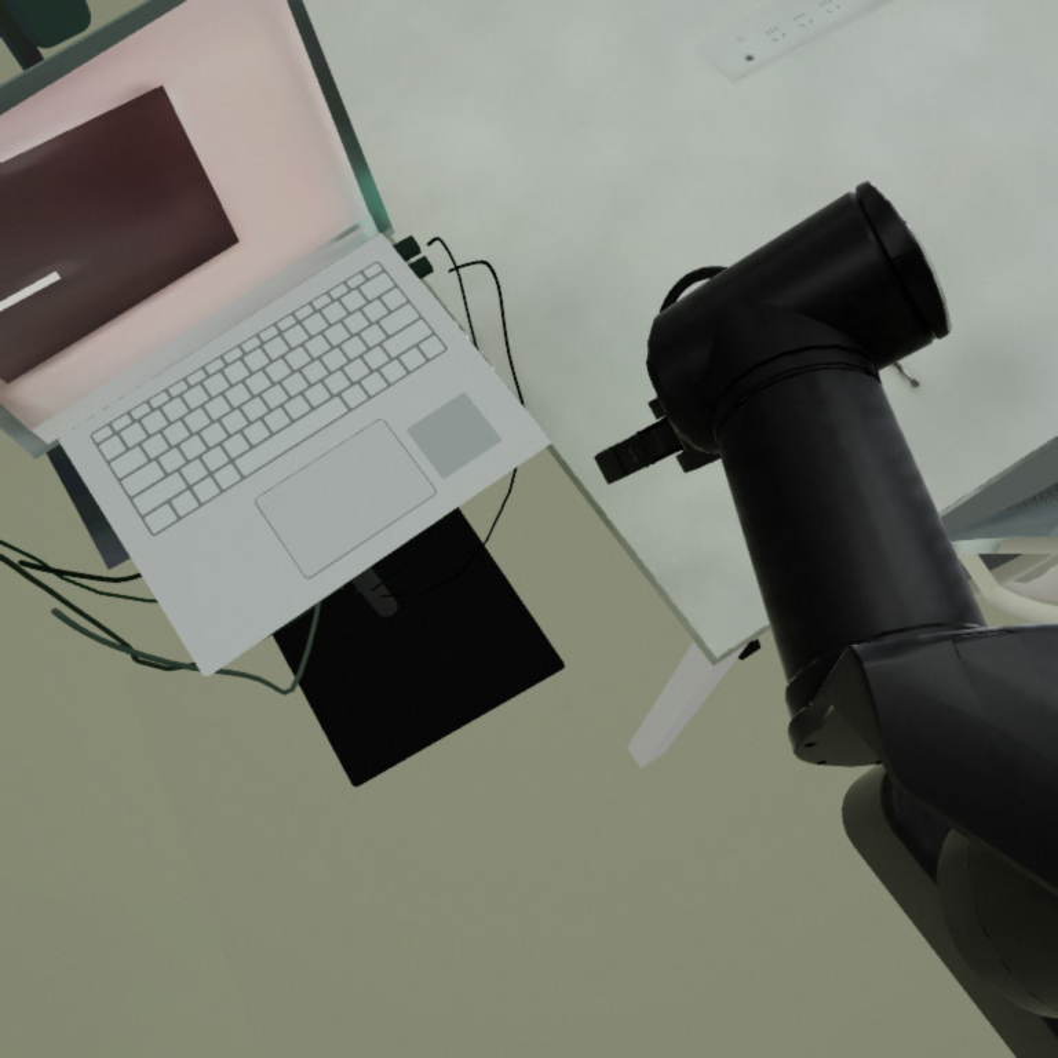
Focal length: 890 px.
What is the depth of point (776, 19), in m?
1.11
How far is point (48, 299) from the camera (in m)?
0.65
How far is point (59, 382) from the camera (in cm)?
69.2
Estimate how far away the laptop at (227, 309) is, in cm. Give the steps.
Physical span: about 35.4 cm
Edge pixels: (8, 433), (388, 219)
Span in pixels = sqrt((388 - 8)^2 + (433 - 219)^2) = 436 px
Depth = focal length * physical span / span in pixels = 890 * 35.4 / 436 = 72.3 cm
